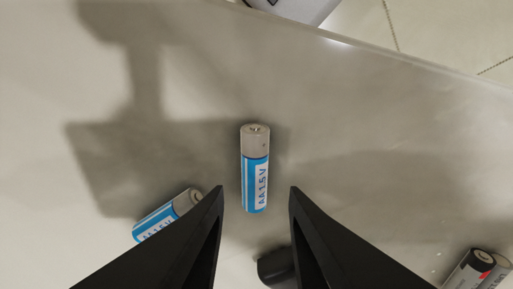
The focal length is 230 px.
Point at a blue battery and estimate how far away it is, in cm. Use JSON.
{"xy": [253, 157], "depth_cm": 10.8}
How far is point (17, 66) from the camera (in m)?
0.101
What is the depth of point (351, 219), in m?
0.148
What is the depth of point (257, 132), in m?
0.104
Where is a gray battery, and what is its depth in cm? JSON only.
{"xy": [477, 259], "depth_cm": 15.2}
